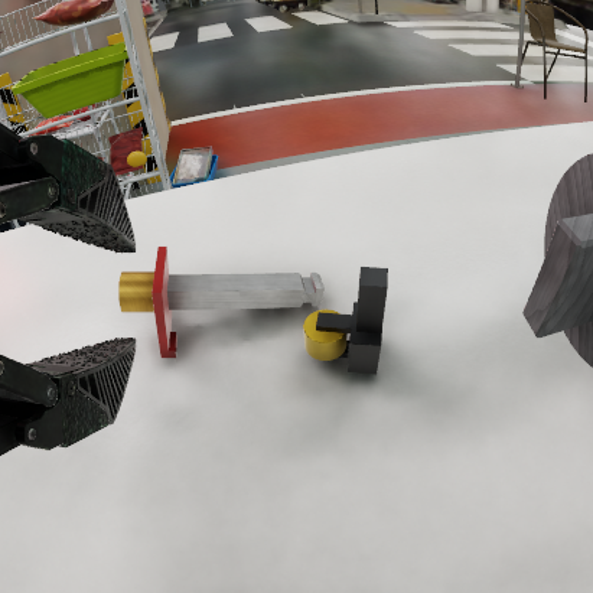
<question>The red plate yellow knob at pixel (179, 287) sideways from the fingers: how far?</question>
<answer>0.9 inches right</answer>
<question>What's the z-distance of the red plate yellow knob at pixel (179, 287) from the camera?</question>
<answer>about 8.4 inches</answer>
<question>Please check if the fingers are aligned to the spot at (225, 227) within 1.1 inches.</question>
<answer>no</answer>
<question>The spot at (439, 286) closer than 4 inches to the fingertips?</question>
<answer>no</answer>
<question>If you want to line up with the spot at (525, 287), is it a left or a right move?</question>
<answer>right</answer>
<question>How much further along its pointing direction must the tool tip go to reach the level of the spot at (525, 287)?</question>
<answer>about 1.8 inches</answer>
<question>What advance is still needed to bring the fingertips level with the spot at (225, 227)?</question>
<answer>about 4.1 inches</answer>
